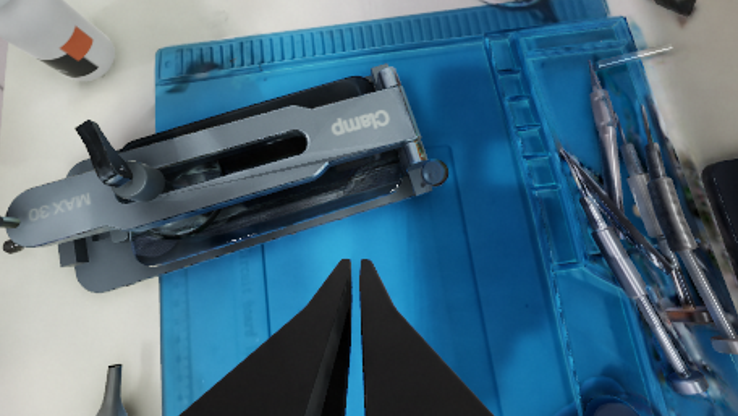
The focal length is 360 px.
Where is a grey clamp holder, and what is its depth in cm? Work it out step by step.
Position in the image: (99, 216)
Opposite edges: (7, 234), (410, 108)
Size in the image = √((410 − 7)² + (234 − 108)²) = 422 px
True size ≈ 19.8 cm
Depth = focal length × true size / size in the image = 360 × 19.8 / 422 = 16.9 cm
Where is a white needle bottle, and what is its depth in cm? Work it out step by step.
Position in the image: (59, 31)
Opposite edges: (30, 56), (71, 6)
Size in the image = √((71 − 30)² + (56 − 6)²) = 65 px
True size ≈ 3.5 cm
Depth = focal length × true size / size in the image = 360 × 3.5 / 65 = 19.4 cm
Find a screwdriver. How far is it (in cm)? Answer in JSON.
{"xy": [661, 198], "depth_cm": 18.9}
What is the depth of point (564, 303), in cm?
20.0
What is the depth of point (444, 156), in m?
0.217
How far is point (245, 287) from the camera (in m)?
0.203
